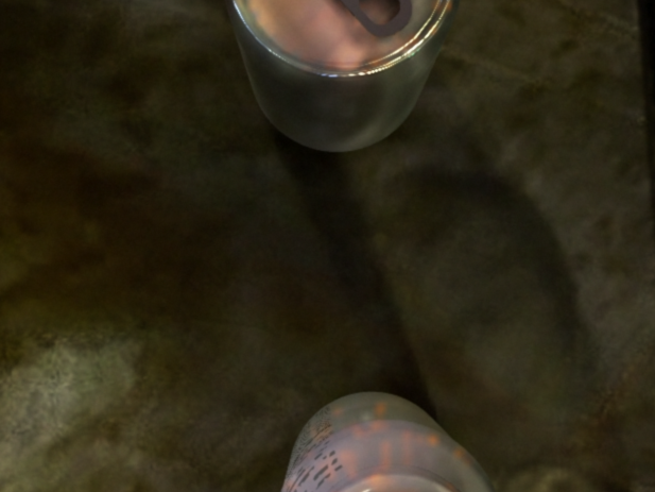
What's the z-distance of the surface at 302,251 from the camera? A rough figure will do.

19 in

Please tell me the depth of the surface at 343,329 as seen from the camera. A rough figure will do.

19 in

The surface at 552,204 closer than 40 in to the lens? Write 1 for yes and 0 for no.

1

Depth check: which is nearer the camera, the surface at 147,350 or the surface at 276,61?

the surface at 276,61

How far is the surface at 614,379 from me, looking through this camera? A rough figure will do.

19 in

